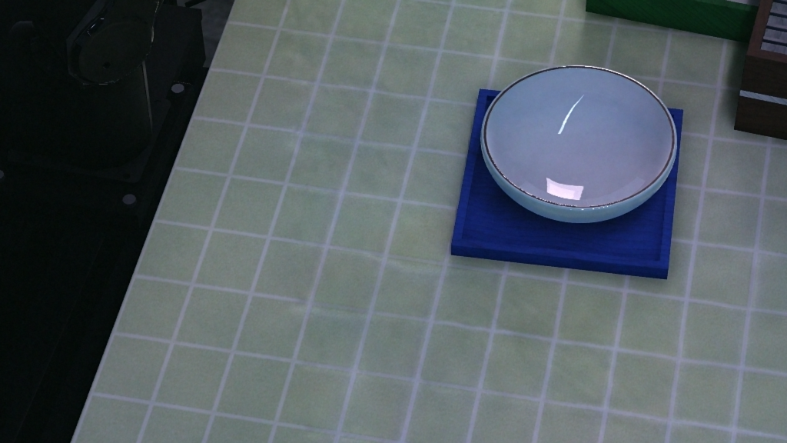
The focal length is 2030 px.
Measured side to side, is the pale blue bowl larger than 0.09 meters? Answer yes or no.
yes
